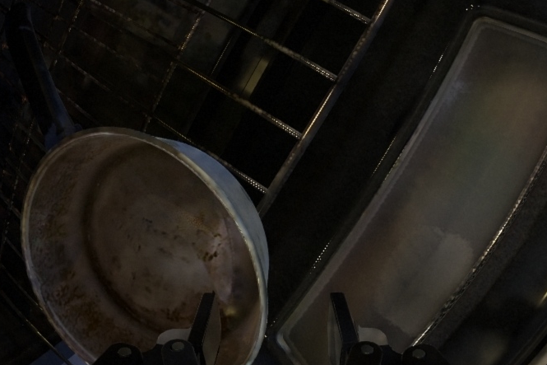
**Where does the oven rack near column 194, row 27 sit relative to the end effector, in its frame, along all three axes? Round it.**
left 0.08 m, then up 0.16 m, then forward 0.19 m

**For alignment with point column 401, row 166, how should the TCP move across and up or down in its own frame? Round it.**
right 0.12 m, then up 0.03 m

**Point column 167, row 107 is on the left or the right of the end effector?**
left

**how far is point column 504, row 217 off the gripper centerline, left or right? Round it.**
right 0.18 m

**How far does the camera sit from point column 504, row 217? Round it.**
0.23 m

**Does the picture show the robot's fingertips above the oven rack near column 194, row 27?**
no

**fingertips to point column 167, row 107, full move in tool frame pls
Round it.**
left 0.16 m, then up 0.07 m, then forward 0.36 m

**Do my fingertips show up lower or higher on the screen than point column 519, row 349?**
higher

